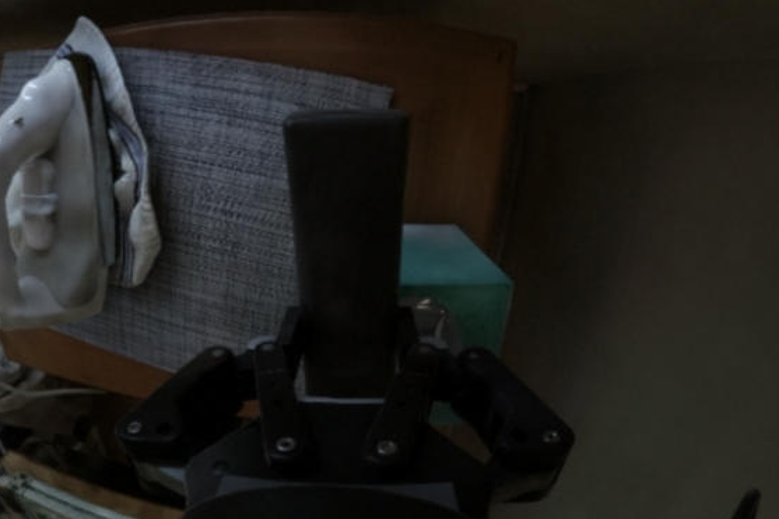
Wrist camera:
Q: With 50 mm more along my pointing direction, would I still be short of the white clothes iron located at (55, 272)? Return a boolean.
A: True
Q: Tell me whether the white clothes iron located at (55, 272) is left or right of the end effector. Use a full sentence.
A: The side of the gripper that the white clothes iron located at (55, 272) is on is the left.
